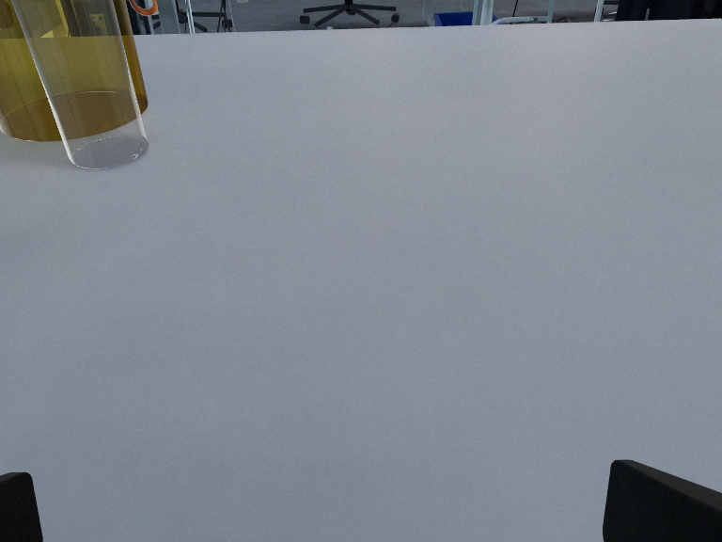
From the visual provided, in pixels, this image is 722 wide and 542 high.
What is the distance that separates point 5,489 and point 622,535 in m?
0.09

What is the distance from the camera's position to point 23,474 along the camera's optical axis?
87 mm

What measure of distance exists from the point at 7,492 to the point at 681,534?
0.09 metres

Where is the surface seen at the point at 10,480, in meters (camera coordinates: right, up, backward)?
(-0.051, -0.030, -0.084)

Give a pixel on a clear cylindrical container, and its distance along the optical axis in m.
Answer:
[108, 120], 0.455 m

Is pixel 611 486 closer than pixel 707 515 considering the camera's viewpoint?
No

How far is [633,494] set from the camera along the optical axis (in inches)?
3.17

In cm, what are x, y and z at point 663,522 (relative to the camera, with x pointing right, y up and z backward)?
(3.8, -3.1, -7.2)

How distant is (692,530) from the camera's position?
6.7cm

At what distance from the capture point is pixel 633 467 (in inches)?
3.20

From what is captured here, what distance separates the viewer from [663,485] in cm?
7.3

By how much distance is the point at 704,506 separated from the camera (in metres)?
0.06

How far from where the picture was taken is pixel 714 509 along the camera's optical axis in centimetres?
6.3

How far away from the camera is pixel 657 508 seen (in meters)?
0.07

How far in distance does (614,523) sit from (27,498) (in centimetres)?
8.9

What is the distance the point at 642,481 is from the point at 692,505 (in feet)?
0.04
